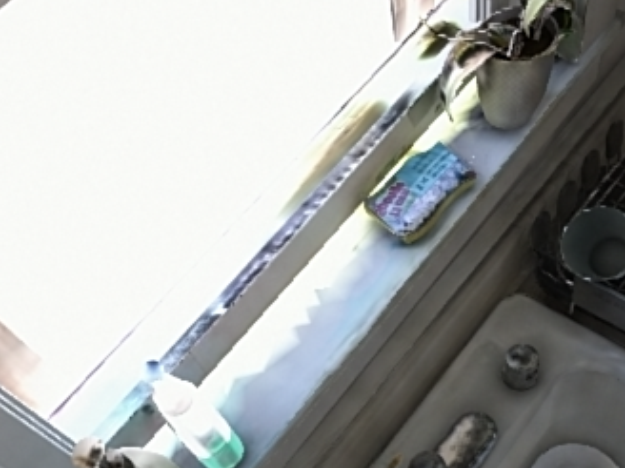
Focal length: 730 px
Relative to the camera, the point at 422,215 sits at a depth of 792 millimeters.
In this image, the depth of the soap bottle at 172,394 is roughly 585 millimeters.
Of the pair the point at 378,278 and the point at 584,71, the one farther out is the point at 584,71.
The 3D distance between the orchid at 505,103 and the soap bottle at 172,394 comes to 484 millimeters.
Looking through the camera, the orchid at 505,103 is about 824 millimeters away.
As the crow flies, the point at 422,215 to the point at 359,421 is 264 millimeters.
